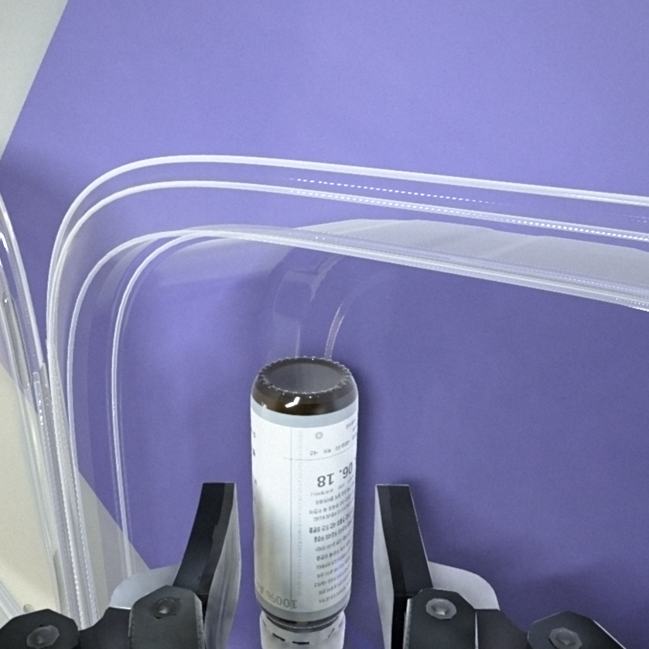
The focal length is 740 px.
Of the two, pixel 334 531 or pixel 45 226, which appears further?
pixel 45 226

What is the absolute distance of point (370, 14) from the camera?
0.482 feet

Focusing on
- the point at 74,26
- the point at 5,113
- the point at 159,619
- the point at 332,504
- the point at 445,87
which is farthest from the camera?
the point at 5,113

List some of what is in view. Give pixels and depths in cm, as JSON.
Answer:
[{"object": "white-labeled bottle", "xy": [285, 510], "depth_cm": 16.3}]

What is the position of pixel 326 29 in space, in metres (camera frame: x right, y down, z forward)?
(0.000, -0.060, 0.153)

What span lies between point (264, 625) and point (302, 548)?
33mm

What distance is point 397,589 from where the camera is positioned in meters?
0.130

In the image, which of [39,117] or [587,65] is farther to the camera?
[39,117]

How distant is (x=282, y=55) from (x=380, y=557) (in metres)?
0.109

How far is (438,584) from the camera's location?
0.447 feet

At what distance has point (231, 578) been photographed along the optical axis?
147 millimetres

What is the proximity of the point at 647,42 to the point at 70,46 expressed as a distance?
0.140 metres

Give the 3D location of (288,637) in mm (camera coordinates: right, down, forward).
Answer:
(-9, 77, 178)

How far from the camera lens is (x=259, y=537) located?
0.563 feet

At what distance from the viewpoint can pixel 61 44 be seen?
0.194 metres

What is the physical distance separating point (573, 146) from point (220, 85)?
0.081 m

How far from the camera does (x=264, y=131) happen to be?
0.551ft

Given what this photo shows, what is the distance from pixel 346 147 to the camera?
0.158 metres
